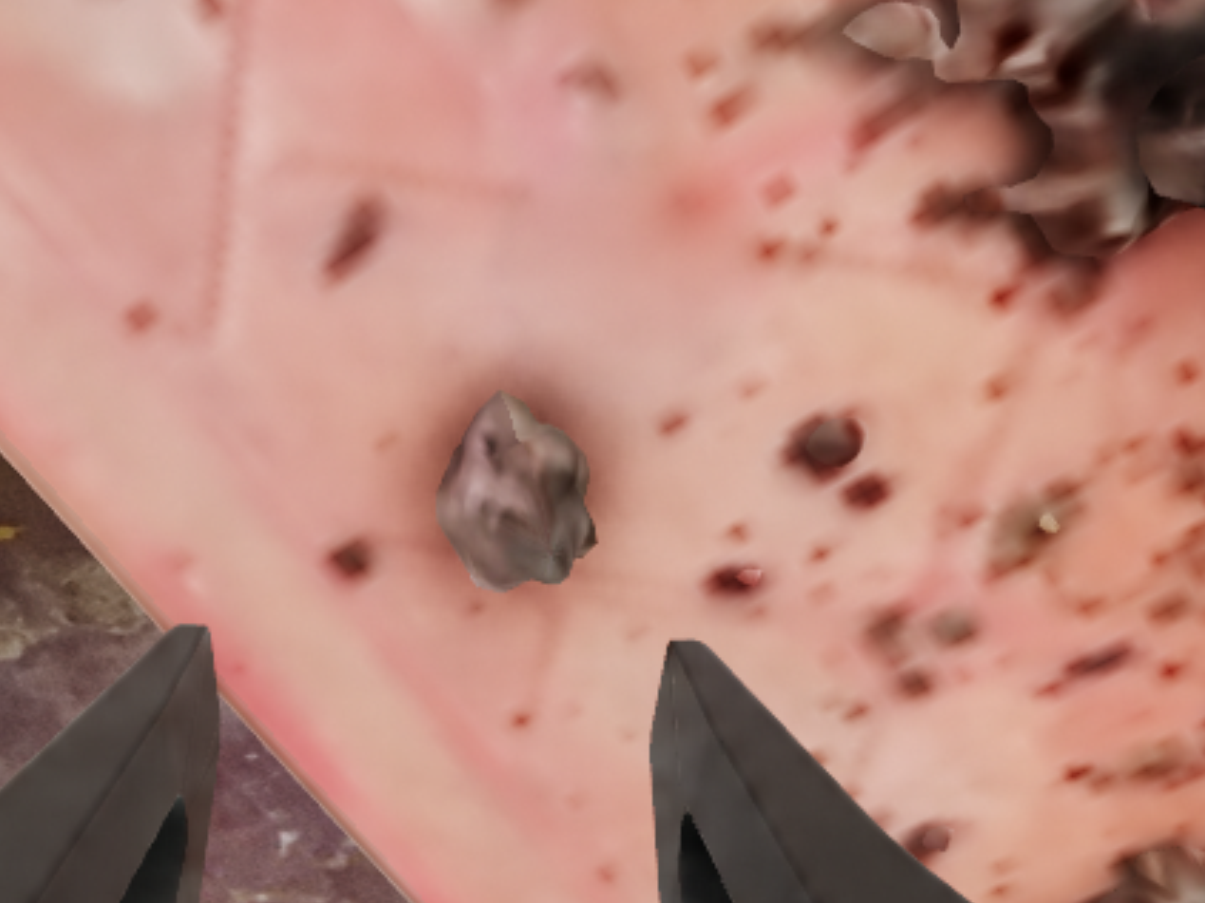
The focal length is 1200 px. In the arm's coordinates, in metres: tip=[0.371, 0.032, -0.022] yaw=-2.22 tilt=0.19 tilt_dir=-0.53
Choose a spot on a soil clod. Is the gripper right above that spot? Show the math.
Soil clod: pixel (514, 525)
Going straight down, the gripper lands at: (449, 512)
Error right in the picture: about 0.008 m
Error up in the picture: about 0.001 m
Picture right, in the arm's axes = (cos(yaw), sin(yaw)) = (cos(-2.22), sin(-2.22)) = (-0.605, -0.797)
Picture up, in the arm's axes = (-sin(yaw), cos(yaw)) = (0.797, -0.605)
Move = error right * picture right + error up * picture up = 0.008 * (-0.605, -0.797) + 0.001 * (0.797, -0.605) = (-0.004, -0.007) m
Goal = tip + move = (0.371, 0.032) + (-0.004, -0.007) = (0.367, 0.025) m
Length of the move = sqrt((-0.004)^2 + (-0.007)^2) = 0.008 m
Lined up (within 0.02 m)? 0.008 < 0.02, so yes
